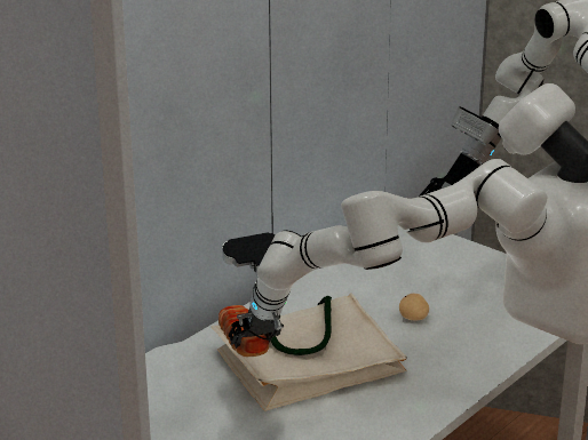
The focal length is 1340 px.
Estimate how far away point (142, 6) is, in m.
2.422
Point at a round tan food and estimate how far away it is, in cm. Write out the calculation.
Position in the image: (419, 306)
Endpoints: (399, 306), (428, 306)
Size in the image = 428 - 399 = 29 px
True size ≈ 6.0 cm
Depth = focal length · true size / size in the image = 1340 · 6.0 / 29 = 277.2 cm
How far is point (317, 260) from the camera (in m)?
2.023
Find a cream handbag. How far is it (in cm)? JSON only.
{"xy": [324, 342], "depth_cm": 262.4}
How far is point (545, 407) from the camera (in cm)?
371.3
